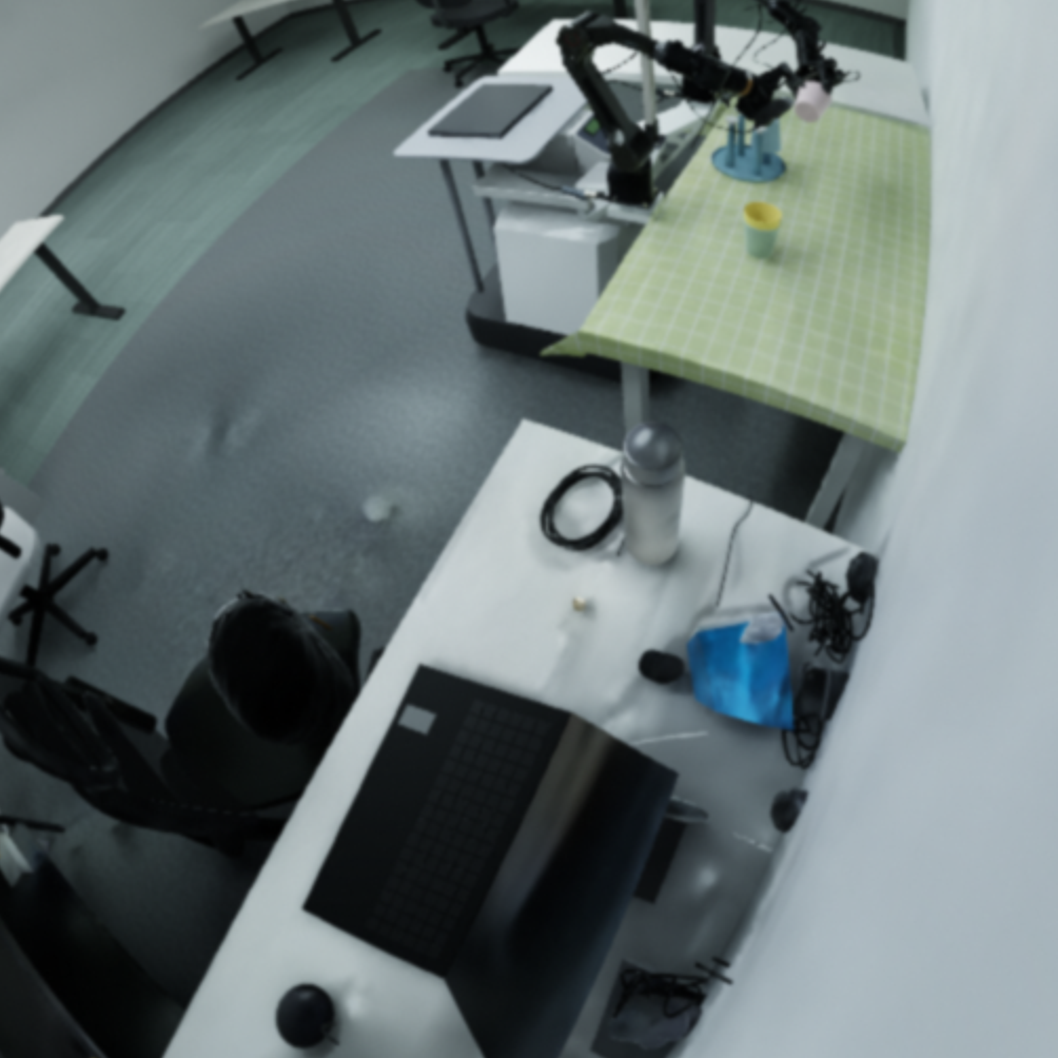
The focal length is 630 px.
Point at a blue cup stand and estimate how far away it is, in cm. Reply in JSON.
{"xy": [761, 169], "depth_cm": 115.9}
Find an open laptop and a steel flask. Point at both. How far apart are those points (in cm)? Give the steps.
Open laptop: at (508, 858), depth ≈ 76.2 cm
Steel flask: at (650, 544), depth ≈ 82.3 cm
Gap in the image plane ≈ 45.0 cm
Depth gap = 82.3 − 76.2 = 6.1 cm
Distance = √(gap in the image plane² + depth gap²) = √(45.0² + 6.1²) = 45.4 cm
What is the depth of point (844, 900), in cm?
40.5
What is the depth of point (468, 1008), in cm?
65.1
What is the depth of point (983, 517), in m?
0.424
